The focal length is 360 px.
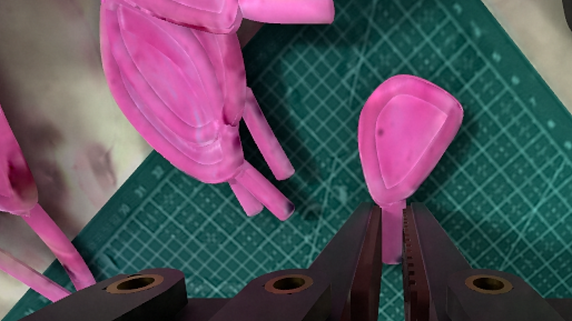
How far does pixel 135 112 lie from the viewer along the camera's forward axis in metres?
0.136

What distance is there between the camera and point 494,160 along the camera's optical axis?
114 mm

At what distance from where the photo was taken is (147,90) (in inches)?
5.25

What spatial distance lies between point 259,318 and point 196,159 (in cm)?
9.5

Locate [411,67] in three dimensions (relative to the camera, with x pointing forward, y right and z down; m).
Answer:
(0.121, 0.044, -0.031)

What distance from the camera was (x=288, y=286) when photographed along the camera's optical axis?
49 millimetres

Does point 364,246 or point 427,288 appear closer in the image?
point 427,288

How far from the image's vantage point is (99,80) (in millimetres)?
156

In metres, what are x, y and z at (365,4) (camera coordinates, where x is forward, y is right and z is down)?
(0.124, 0.028, -0.050)

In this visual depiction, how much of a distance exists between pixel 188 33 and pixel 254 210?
5.6cm

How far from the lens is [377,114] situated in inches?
4.42

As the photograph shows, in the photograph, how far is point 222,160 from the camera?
0.411 feet

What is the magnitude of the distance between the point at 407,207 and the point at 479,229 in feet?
0.104

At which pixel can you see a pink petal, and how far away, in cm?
[392, 158], 11.2 cm

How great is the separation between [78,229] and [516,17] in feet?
0.581

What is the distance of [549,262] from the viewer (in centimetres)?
10.9
